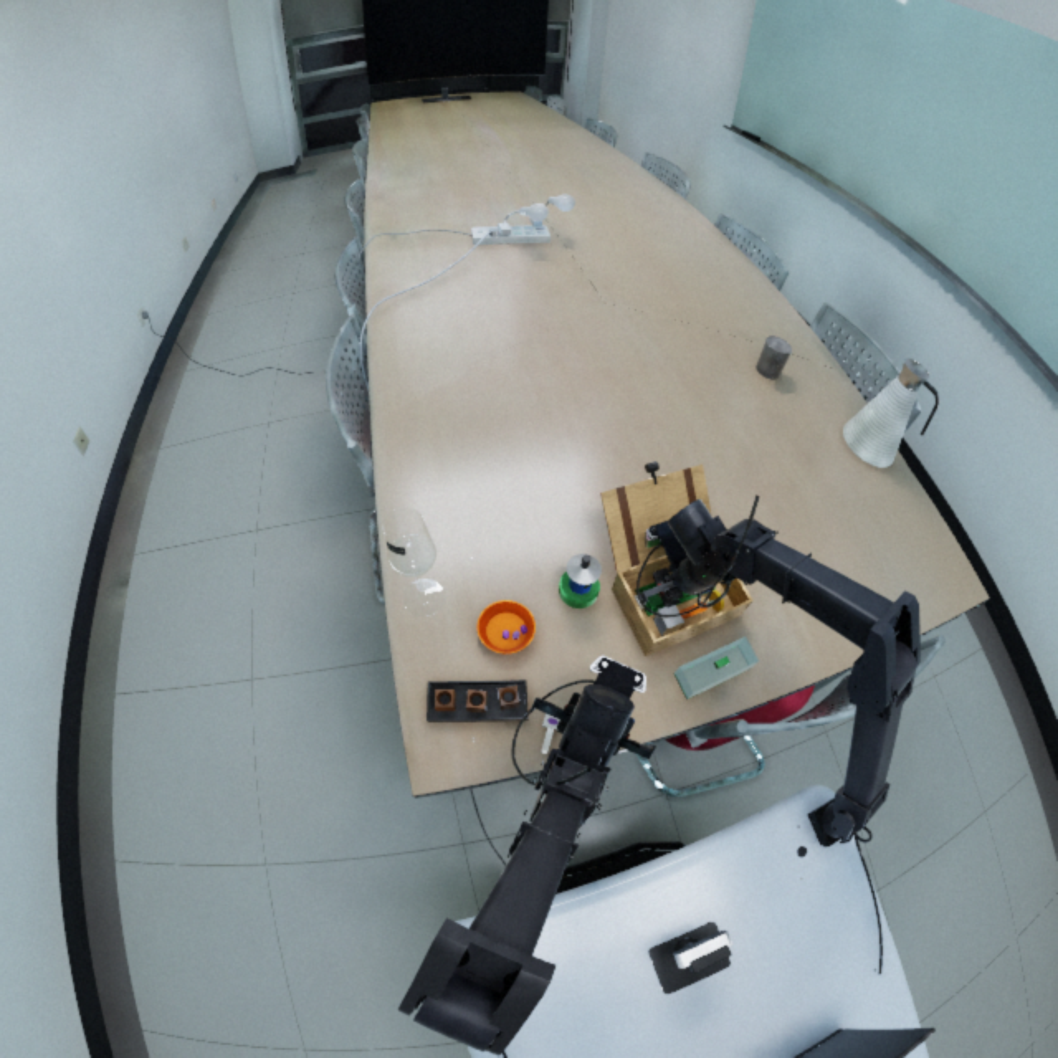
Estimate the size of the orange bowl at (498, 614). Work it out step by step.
Physical size: about 9.5 cm
Edge pixels: (486, 647), (525, 607)
Size in pixels = sqrt((525 - 486)^2 + (647 - 607)^2) = 56 px
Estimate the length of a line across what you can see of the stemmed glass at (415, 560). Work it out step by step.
Physical size: about 6.8 cm
Edge pixels: (392, 570), (436, 553)
Size in pixels = sqrt((436 - 392)^2 + (570 - 553)^2) = 47 px
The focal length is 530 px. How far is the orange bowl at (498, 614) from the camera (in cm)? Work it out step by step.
Depth = focal length * physical size / size in pixels = 530 * 9.5 / 56 = 89.9 cm
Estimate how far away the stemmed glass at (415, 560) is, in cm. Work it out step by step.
Depth = focal length * physical size / size in pixels = 530 * 6.8 / 47 = 76.7 cm
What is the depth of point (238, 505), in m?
1.90
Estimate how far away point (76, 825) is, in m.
1.12
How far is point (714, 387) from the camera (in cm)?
124.7
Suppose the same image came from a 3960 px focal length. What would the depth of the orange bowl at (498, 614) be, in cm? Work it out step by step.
Depth = focal length * physical size / size in pixels = 3960 * 9.5 / 56 = 671.8 cm
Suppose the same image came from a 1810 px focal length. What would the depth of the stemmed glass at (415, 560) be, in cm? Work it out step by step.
Depth = focal length * physical size / size in pixels = 1810 * 6.8 / 47 = 261.9 cm
